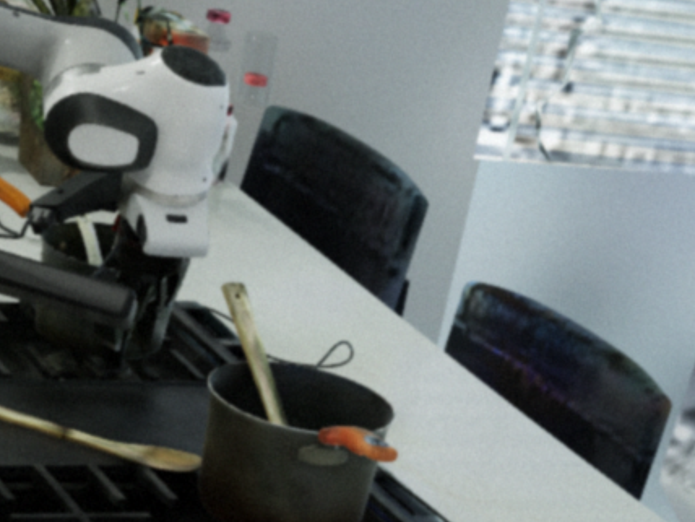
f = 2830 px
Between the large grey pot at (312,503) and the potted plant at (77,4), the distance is 4.1 feet.
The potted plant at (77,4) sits 12.7 feet from the camera.
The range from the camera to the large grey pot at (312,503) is 9.2 feet.
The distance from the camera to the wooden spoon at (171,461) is 9.7 feet.
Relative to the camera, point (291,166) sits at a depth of 14.6 feet.
